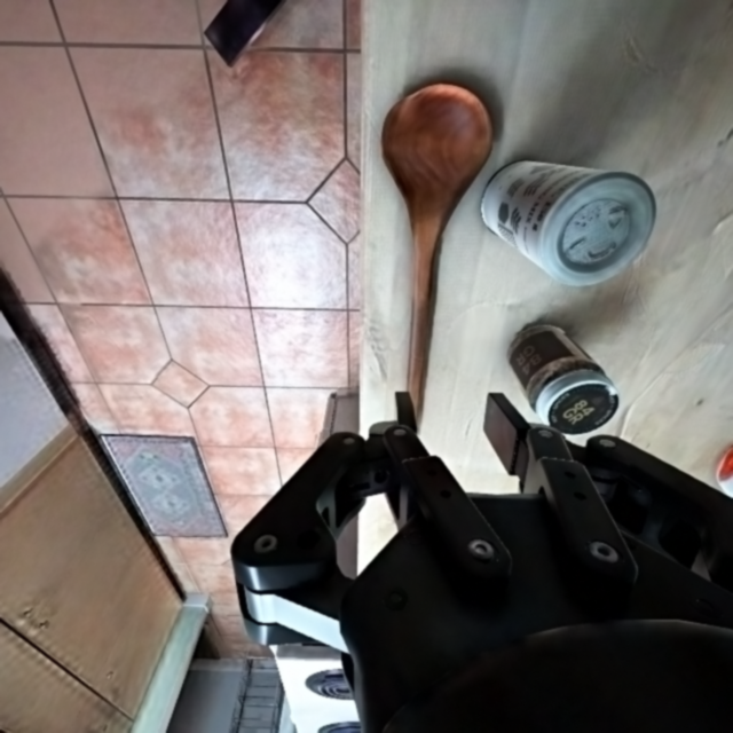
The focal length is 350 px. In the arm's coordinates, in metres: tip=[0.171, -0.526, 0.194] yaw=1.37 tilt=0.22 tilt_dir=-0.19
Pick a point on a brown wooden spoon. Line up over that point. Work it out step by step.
Brown wooden spoon: at (442, 117)
Spot straight below the gripper: (419, 305)
Error right in the picture: about 0.006 m
Error up in the picture: about 0.125 m
Picture right, in the arm's axes = (cos(yaw), sin(yaw)) = (cos(1.37), sin(1.37)) = (0.199, 0.980)
Picture up, in the arm's axes = (-sin(yaw), cos(yaw)) = (-0.980, 0.199)
Move = error right * picture right + error up * picture up = 0.006 * (0.199, 0.980) + 0.125 * (-0.980, 0.199) = (-0.121, 0.031) m
New position = tip + move = (0.171, -0.526) + (-0.121, 0.031) = (0.050, -0.495) m
Length of the move = sqrt((-0.121)^2 + 0.031^2) = 0.125 m
Lined up to begin with (within 0.02 m)? 0.125 >= 0.02, so no
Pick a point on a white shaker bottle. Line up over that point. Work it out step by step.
White shaker bottle: at (569, 241)
Spot straight below the gripper: (419, 305)
Error right in the picture: about 0.056 m
Error up in the picture: about 0.073 m
Picture right, in the arm's axes = (cos(yaw), sin(yaw)) = (cos(1.37), sin(1.37)) = (0.199, 0.980)
Picture up, in the arm's axes = (-sin(yaw), cos(yaw)) = (-0.980, 0.199)
Move = error right * picture right + error up * picture up = 0.056 * (0.199, 0.980) + 0.073 * (-0.980, 0.199) = (-0.060, 0.069) m
New position = tip + move = (0.171, -0.526) + (-0.060, 0.069) = (0.111, -0.457) m
Length of the move = sqrt((-0.060)^2 + 0.069^2) = 0.091 m
Lined up to begin with (within 0.02 m)? 0.091 >= 0.02, so no
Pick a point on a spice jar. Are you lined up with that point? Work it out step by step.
Spice jar: at (549, 345)
Spot straight below the gripper: (419, 305)
Error right in the picture: about 0.102 m
Error up in the picture: about -0.023 m
Picture right, in the arm's axes = (cos(yaw), sin(yaw)) = (cos(1.37), sin(1.37)) = (0.199, 0.980)
Picture up, in the arm's axes = (-sin(yaw), cos(yaw)) = (-0.980, 0.199)
Move = error right * picture right + error up * picture up = 0.102 * (0.199, 0.980) + (-0.023) * (-0.980, 0.199) = (0.043, 0.095) m
New position = tip + move = (0.171, -0.526) + (0.043, 0.095) = (0.214, -0.431) m
Length of the move = sqrt(0.043^2 + 0.095^2) = 0.104 m
Lined up (within 0.02 m)? 0.104 >= 0.02, so no
